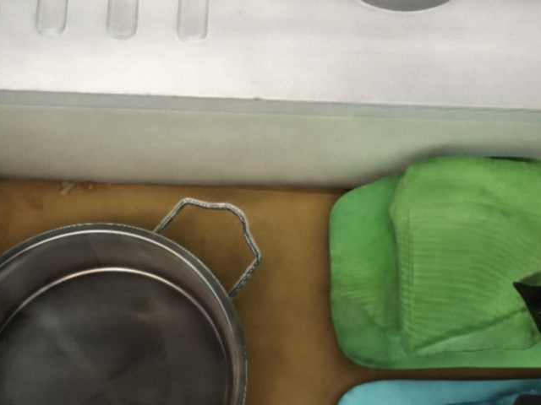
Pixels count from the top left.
Query: how about the surface at <18, 25>, is it farther than 79 millimetres from the camera
(Y/N)
Result: Y
Query: In this picture, how far from the camera is the surface at <333, 386>?
Result: It's 257 millimetres away.
Query: From where the camera is, is the surface at <289, 40> the more distant one compared to the surface at <76, 380>? (Y/N)
Result: N
